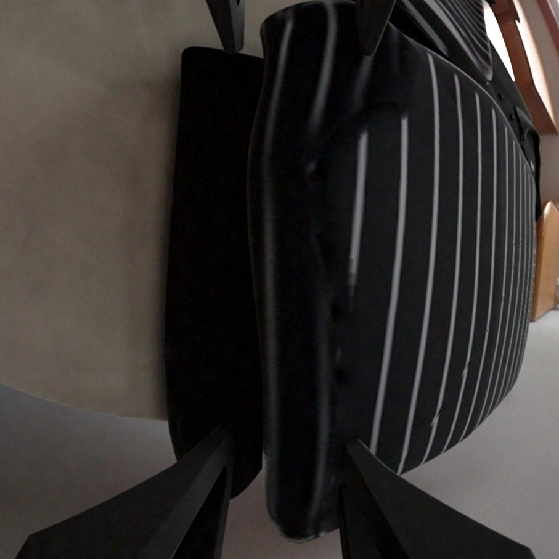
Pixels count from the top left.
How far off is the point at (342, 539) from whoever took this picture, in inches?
approx. 2.8 inches
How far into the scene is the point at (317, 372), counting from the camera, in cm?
approx. 7.9 centimeters
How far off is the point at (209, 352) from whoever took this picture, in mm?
approx. 100 millimeters
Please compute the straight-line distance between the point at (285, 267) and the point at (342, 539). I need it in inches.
approx. 3.3 inches
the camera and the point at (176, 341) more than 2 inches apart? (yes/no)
yes
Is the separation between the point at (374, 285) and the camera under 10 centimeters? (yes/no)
yes
